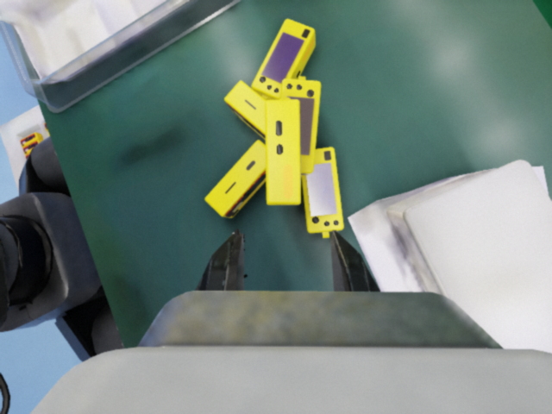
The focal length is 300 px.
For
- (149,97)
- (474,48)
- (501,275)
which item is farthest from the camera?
(149,97)

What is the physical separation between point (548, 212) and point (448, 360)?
180mm

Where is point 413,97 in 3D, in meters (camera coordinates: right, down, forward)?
(0.106, -0.084, 0.230)

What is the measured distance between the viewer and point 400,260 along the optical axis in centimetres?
21.9

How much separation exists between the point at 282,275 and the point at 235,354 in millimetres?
213

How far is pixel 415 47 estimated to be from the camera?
0.233 meters

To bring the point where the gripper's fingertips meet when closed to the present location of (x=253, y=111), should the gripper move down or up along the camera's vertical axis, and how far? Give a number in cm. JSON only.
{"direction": "up", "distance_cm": 8.4}

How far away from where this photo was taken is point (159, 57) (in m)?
0.266

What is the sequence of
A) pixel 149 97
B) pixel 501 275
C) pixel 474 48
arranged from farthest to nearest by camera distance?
pixel 149 97
pixel 474 48
pixel 501 275

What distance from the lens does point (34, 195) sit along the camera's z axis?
1.032 feet

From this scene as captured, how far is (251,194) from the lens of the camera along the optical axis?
23.5 centimetres

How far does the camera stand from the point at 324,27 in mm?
246

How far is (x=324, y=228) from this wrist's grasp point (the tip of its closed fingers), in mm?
74

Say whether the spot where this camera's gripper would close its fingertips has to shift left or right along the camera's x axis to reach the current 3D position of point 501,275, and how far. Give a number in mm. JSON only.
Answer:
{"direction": "right", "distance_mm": 112}

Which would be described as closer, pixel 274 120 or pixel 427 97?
pixel 274 120

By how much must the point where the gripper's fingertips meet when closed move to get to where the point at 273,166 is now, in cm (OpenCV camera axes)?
(-0.6, -3.6, 2.7)

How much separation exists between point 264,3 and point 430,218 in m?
0.224

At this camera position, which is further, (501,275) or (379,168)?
(379,168)

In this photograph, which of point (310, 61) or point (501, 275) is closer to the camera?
point (501, 275)

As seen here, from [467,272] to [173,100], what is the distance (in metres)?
0.251

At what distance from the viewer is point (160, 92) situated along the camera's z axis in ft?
0.862

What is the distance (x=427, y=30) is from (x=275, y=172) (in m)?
0.178

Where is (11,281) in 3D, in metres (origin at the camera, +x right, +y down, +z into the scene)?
(-0.237, 0.067, 0.267)

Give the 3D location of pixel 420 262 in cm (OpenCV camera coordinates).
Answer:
(8.9, 3.4, 18.5)

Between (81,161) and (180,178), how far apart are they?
0.319 feet

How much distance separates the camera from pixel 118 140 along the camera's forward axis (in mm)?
265

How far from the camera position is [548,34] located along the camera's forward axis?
21.9 centimetres
